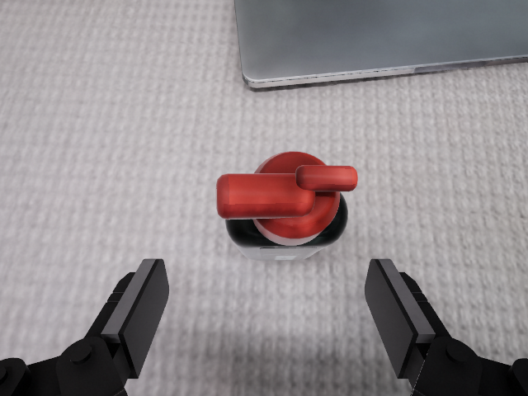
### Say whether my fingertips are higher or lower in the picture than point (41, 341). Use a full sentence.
In the picture, the fingertips appear higher than point (41, 341).

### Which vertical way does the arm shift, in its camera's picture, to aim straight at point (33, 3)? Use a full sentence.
Aiming the end effector at point (33, 3) requires, in the camera image, a move up.

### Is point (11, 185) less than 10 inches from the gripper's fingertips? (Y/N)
Y

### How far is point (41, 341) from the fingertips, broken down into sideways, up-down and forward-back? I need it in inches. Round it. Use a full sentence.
The end effector reaches point (41, 341) with its fingertips after moving 5 inches to the left, 3 inches down and 0 inches forward.

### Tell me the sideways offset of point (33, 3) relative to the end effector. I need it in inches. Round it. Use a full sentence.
Taken left-right from the claw, point (33, 3) is located 8 inches to the left.

